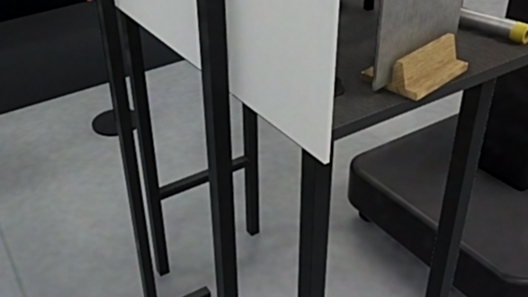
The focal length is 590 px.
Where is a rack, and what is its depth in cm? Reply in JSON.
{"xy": [416, 75], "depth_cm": 71.2}
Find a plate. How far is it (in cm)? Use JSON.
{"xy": [421, 19], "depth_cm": 71.1}
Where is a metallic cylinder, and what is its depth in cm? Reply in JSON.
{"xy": [496, 25], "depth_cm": 81.8}
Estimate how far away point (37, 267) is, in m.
1.70
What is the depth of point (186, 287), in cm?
159.1
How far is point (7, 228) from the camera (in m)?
1.86
